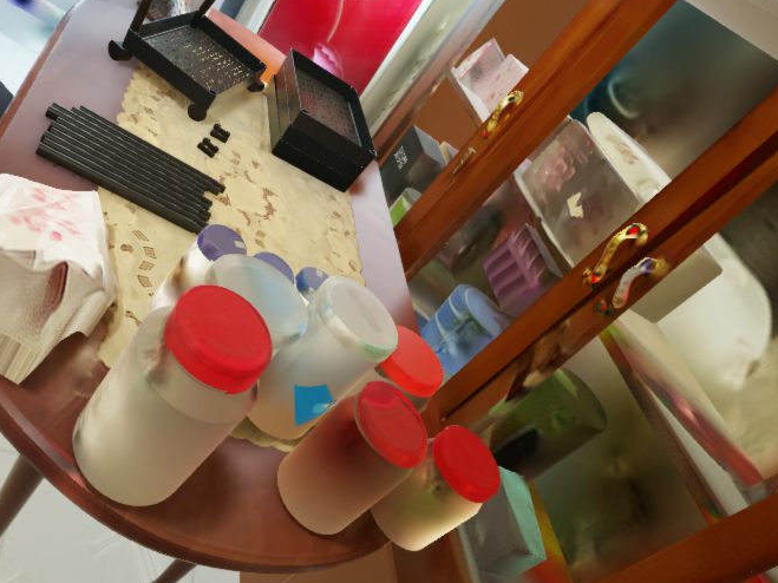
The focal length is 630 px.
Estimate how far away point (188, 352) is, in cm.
49.5
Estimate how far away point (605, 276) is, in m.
0.88
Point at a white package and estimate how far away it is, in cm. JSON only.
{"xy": [50, 234], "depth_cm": 66.2}
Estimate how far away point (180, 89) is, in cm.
114.7
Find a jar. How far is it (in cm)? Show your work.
Location: (149, 458)
Opposite edges: (107, 373), (205, 458)
Apparent size = sqrt((205 - 107)^2 + (458 - 373)^2) = 130 px
Actual size: about 11.4 cm
Depth = focal length * actual size / apparent size = 630 * 11.4 / 130 = 55.2 cm
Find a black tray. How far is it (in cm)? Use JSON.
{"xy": [299, 157], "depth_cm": 128.7}
